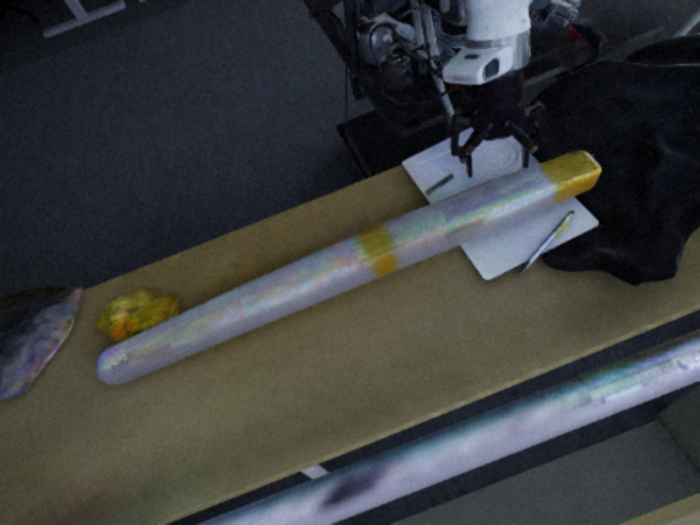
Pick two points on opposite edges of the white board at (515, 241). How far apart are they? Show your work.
Physical size ≈ 20.3 cm
Edges: (471, 264), (585, 207)
Size in the image = sqrt((585 - 471)^2 + (264 - 207)^2) = 127 px
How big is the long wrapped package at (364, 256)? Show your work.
Physical size ≈ 83.7 cm
Edges: (95, 367), (597, 161)
Size in the image = sqrt((597 - 95)^2 + (367 - 161)^2) = 543 px
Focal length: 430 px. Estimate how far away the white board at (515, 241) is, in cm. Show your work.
Distance from the camera = focal length * physical size / size in the image = 430 * 20.3 / 127 = 68.7 cm
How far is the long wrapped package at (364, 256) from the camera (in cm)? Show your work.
Distance from the camera = focal length * physical size / size in the image = 430 * 83.7 / 543 = 66.3 cm
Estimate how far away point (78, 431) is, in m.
0.683
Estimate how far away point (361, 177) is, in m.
1.831
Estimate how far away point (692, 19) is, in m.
1.690
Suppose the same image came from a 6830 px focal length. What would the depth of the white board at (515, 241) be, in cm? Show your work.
Distance from the camera = focal length * physical size / size in the image = 6830 * 20.3 / 127 = 1091.7 cm
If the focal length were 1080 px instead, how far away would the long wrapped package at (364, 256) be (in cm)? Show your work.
Distance from the camera = focal length * physical size / size in the image = 1080 * 83.7 / 543 = 166.5 cm
